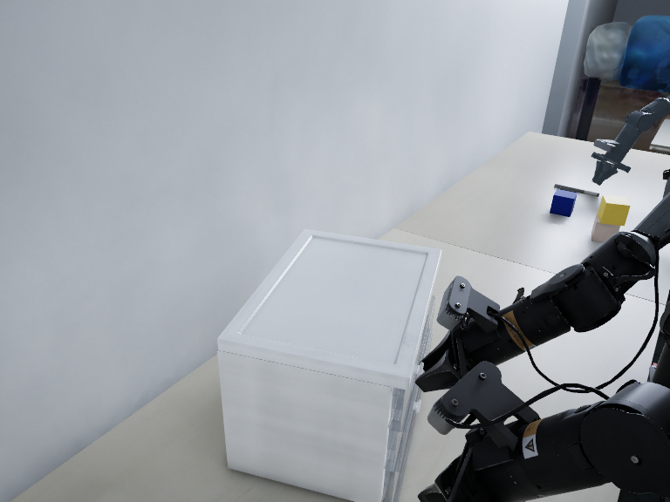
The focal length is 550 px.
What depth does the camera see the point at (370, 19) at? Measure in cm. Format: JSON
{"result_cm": 116.4}
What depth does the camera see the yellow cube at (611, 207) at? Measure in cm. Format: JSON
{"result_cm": 145.9}
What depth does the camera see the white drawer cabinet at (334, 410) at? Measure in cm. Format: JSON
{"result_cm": 69.7}
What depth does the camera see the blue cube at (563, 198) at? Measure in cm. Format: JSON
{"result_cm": 165.2}
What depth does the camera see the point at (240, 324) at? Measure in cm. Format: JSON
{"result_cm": 72.9}
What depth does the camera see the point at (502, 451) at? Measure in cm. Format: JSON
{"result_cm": 45.1}
